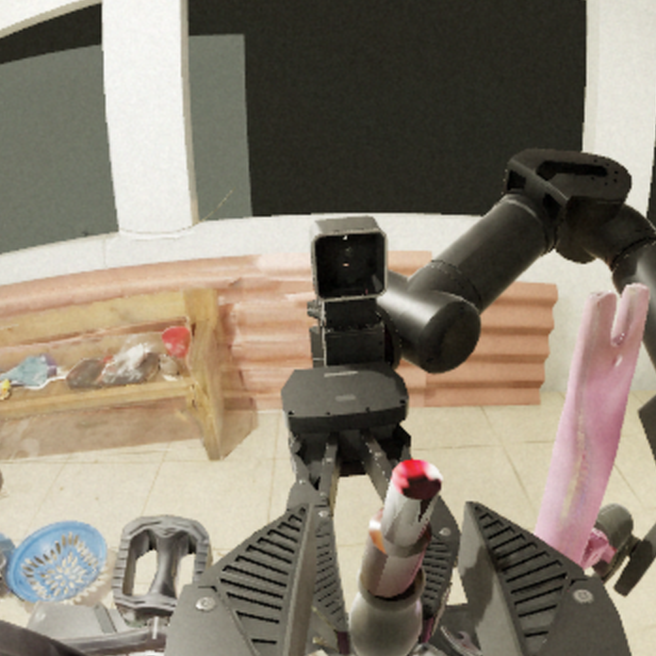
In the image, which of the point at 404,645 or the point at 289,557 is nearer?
the point at 289,557

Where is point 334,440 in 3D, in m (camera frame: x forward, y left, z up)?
(0.279, -0.004, -0.067)

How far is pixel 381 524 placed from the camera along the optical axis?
125 mm

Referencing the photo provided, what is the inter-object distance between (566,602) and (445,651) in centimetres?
61.0

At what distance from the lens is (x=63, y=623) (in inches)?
23.26

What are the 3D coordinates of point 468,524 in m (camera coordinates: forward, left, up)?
(0.130, -0.043, -0.059)

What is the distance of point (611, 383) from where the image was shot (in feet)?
0.49

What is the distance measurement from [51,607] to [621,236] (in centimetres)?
99.7

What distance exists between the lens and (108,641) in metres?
0.21

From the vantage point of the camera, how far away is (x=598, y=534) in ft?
0.60

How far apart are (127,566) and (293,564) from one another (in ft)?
0.71

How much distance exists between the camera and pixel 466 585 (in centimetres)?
12.6

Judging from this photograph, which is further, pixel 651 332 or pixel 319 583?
pixel 651 332

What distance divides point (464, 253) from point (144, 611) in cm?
40.2

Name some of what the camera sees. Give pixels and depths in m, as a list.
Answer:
- wooden bench (198, 374): 2.004 m
- blue plastic basket (31, 551): 1.507 m

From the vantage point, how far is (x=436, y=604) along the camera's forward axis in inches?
6.97

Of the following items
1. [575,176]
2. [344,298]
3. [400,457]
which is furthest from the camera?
[575,176]

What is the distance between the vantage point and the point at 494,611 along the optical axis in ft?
0.31
